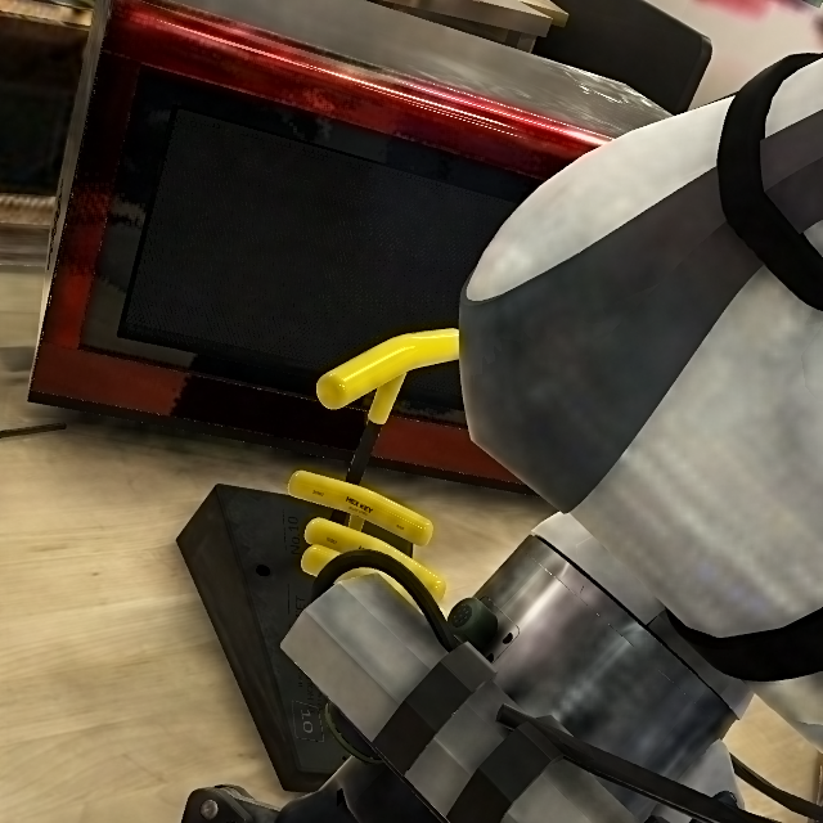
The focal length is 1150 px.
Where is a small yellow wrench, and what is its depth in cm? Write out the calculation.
Location: (341, 495)
Edges: (290, 479), (429, 538)
Size in the image = √((429 − 290)² + (538 − 479)²) = 151 px
Physical size ≈ 7.8 cm
Distance = focal length × physical size / size in the image = 1150 × 7.8 / 151 = 59.4 cm
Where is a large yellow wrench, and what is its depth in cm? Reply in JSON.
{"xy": [373, 364], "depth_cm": 58.1}
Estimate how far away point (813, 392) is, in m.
0.232
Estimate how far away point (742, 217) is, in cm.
21.2
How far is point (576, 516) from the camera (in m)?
0.276
